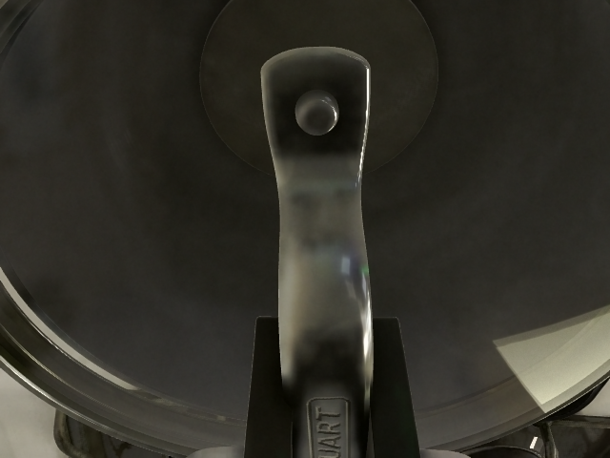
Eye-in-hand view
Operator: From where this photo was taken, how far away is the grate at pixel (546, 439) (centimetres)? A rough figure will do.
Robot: 41 centimetres
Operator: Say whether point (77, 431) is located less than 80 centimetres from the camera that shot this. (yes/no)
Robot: yes
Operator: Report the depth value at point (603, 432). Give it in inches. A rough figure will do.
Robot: 19 inches
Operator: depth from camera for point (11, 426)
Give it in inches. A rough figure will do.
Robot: 17 inches
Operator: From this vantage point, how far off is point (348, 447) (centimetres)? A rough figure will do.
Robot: 11 centimetres
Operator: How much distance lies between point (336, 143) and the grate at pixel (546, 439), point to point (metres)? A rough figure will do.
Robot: 0.38 metres
